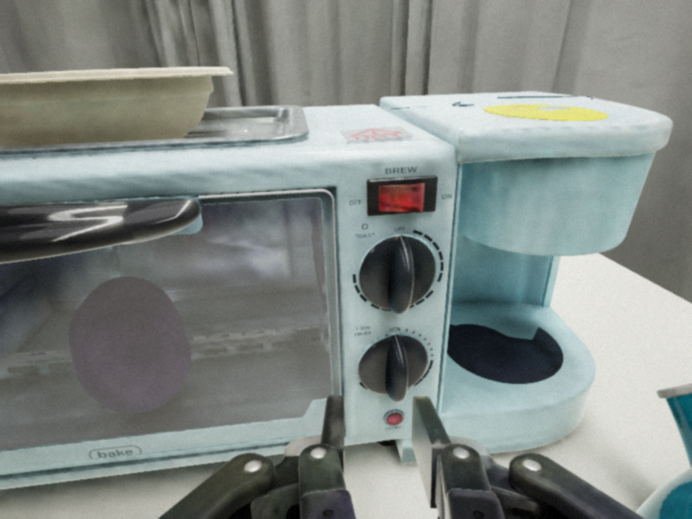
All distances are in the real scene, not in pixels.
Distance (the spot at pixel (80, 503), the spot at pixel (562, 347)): 332 mm
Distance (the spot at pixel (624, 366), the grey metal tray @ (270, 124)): 345 mm
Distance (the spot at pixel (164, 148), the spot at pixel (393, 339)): 142 mm
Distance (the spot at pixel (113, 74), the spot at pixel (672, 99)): 789 mm
